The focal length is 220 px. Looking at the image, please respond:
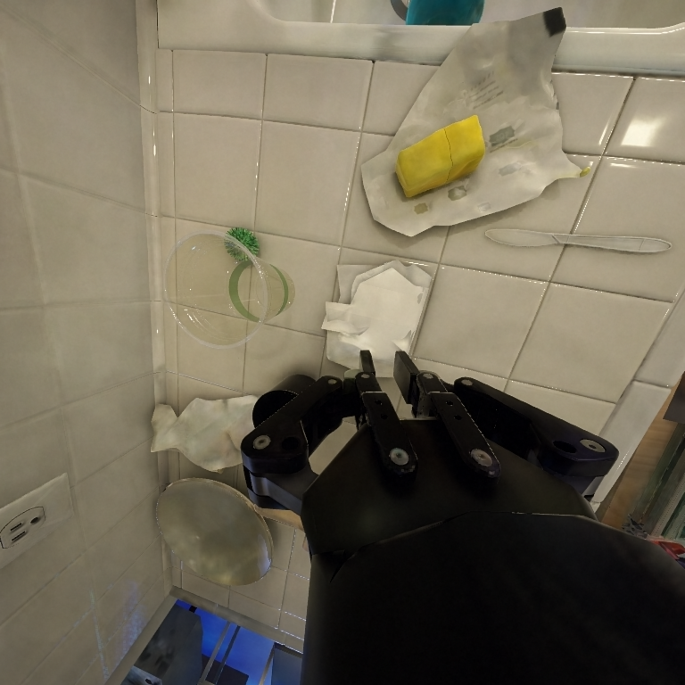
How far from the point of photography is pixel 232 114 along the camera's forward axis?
0.250m

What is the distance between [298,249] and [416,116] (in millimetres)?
171

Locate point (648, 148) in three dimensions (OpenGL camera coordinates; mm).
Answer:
(266, 168, -195)

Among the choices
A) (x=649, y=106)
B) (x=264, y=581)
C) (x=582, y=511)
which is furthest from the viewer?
(x=264, y=581)

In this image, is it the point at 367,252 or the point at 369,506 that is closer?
the point at 369,506

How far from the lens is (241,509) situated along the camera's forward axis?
381 mm

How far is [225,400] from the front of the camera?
1.092 feet

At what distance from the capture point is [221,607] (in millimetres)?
472

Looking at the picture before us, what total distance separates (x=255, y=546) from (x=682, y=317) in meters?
0.635

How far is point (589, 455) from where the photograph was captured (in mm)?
75

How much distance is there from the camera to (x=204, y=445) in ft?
1.066

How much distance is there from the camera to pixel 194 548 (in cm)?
40.8

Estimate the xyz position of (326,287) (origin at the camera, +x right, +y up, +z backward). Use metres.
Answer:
(-0.019, 0.067, -0.274)

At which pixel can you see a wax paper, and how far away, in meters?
[515, 71], 0.193 meters

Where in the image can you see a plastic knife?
(634, 244)

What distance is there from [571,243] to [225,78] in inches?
15.61

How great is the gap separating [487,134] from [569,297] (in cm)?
17.9

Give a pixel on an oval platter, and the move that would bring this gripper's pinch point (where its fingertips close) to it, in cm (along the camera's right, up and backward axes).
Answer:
[196, 507], offset (-28.8, -27.7, -22.9)

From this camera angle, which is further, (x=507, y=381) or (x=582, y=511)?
(x=507, y=381)

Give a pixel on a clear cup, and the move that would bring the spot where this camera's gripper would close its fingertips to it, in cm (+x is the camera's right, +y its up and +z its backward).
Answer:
[228,308], offset (-15.4, 5.3, -7.7)

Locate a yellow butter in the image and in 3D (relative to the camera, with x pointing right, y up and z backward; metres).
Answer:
[431,152], at (0.078, 0.167, -0.197)

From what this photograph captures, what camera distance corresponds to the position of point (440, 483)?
0.068m
